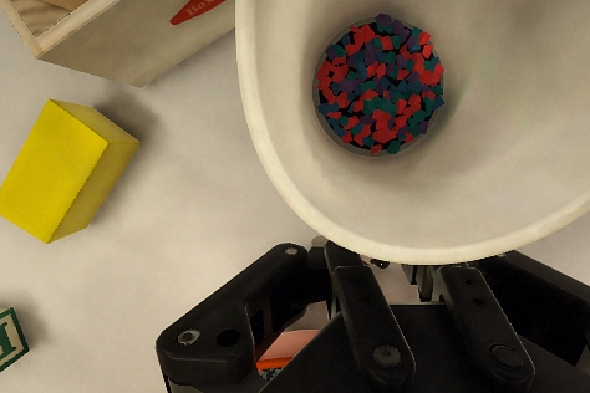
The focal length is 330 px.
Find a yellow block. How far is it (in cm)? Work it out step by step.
Position in the image: (71, 189)
Endpoints: (26, 231), (99, 113)
Span in pixels = sqrt((99 - 26)^2 + (231 - 113)^2) = 139 px
Physical span ≈ 6.4 cm
Distance from the camera = focal length * physical span / span in pixels = 330 * 6.4 / 139 = 15.2 cm
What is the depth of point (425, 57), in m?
0.142
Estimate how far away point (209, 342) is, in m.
0.077
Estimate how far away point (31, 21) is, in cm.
9.9
